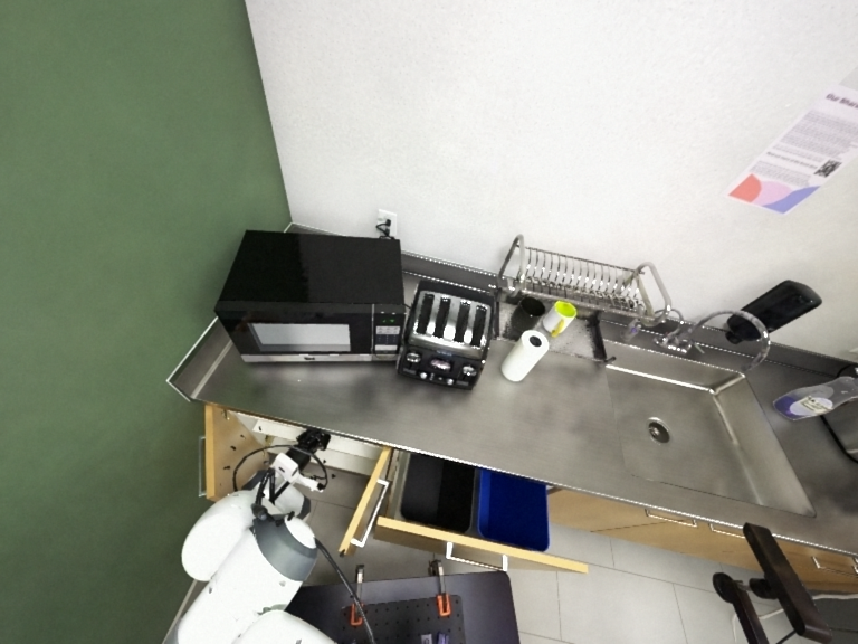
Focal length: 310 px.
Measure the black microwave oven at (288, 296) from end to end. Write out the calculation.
Actual size: about 47.6 cm
Opposite edges: (220, 296), (404, 296)
Size in the image = 404 - 220 = 184 px
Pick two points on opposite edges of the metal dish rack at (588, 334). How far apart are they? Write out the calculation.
Actual size: about 34.7 cm
Opposite edges: (567, 355), (588, 259)
Size in the image = sqrt((588 - 567)^2 + (355 - 259)^2) = 98 px
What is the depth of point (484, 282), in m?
1.324
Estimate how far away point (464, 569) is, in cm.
146.2
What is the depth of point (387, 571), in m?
1.413
